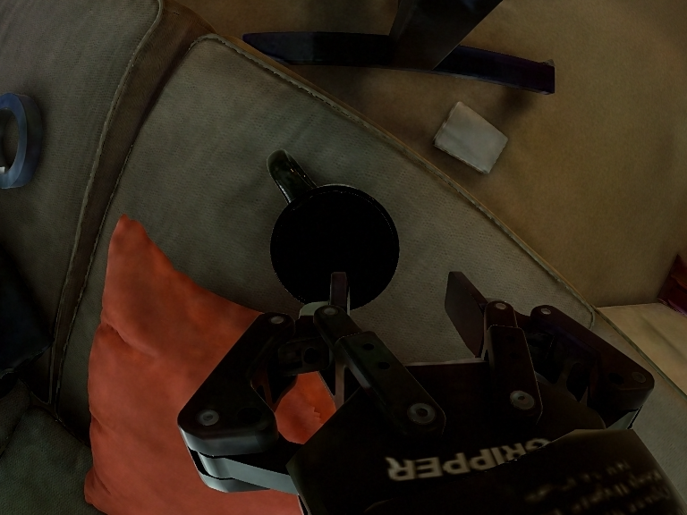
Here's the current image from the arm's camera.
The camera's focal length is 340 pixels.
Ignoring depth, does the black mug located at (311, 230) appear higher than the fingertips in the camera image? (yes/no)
Yes.

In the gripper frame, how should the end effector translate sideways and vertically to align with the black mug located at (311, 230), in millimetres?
Aligning the claw with the black mug located at (311, 230) in the gripper's frame takes 50 millimeters left and 11 millimeters down.

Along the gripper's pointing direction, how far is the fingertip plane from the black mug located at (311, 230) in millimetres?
The gripper's remaining advance to be level with the black mug is 140 millimeters.

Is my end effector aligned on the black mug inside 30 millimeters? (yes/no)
No.

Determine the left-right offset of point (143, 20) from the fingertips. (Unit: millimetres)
To be in line with point (143, 20), the fingertips should slide 207 millimeters left.

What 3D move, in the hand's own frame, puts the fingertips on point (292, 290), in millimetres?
Using the gripper's own axes, the move from the fingertips to point (292, 290) is 59 millimeters left, 25 millimeters down and 48 millimeters forward.

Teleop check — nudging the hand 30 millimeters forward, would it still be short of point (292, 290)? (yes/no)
Yes.

